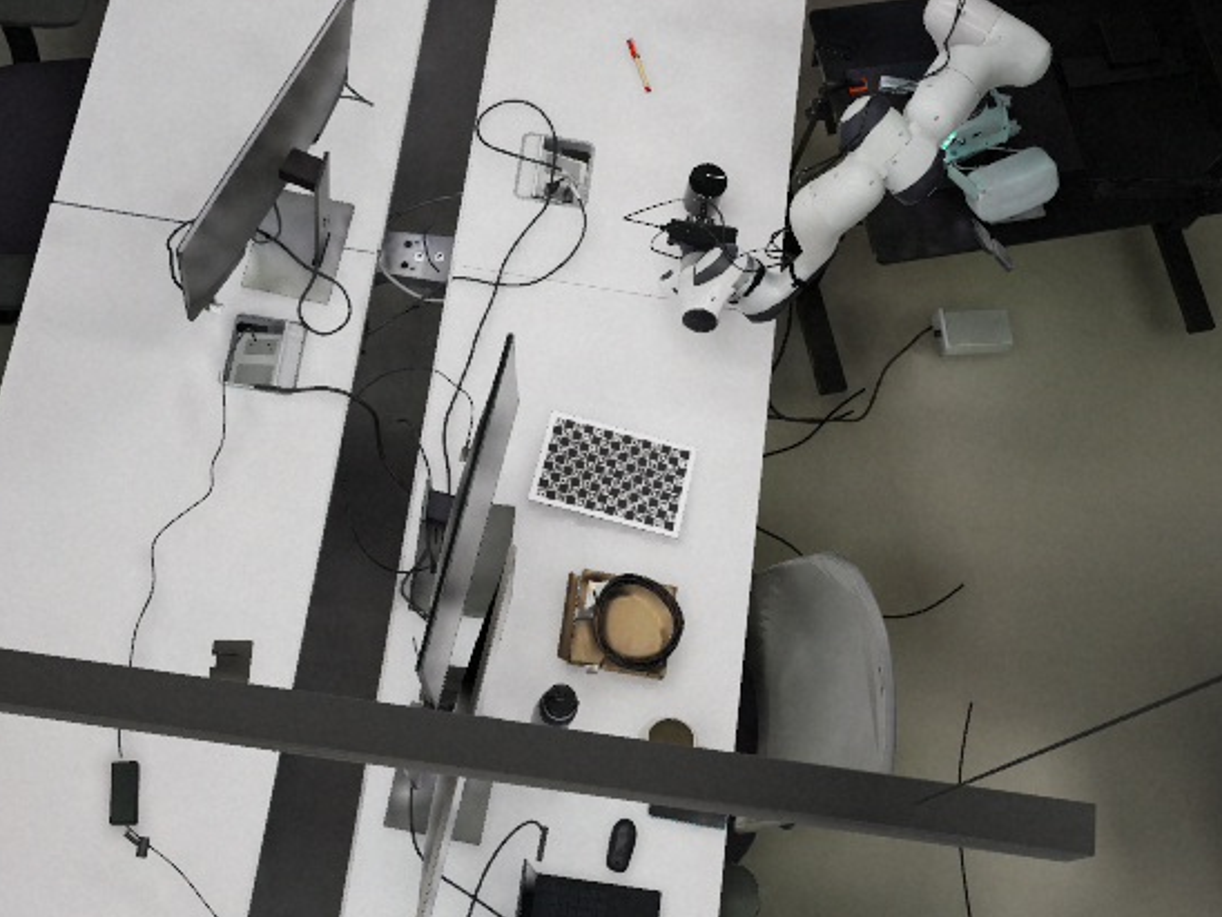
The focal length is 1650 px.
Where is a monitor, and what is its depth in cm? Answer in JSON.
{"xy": [248, 206], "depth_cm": 299.5}
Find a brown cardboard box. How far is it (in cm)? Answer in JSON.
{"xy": [638, 621], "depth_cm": 314.7}
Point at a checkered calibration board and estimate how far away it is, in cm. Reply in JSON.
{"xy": [621, 465], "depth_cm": 328.3}
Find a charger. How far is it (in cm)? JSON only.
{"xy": [128, 799], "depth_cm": 295.4}
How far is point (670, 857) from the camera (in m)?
3.042
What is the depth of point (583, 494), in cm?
324.4
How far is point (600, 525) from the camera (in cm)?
325.0
